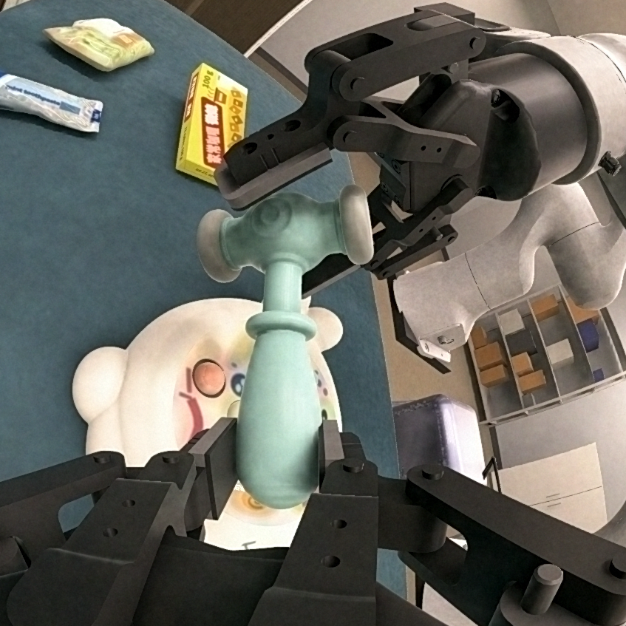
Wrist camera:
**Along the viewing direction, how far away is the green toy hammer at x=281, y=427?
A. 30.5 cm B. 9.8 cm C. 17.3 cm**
B.

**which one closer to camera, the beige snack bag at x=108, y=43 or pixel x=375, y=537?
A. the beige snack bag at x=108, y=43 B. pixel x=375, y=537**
B.

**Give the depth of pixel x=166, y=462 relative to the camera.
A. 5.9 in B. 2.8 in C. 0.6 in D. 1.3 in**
B.

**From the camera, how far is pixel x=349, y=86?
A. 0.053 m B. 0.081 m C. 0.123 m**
B.

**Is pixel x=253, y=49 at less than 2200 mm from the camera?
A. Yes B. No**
A.

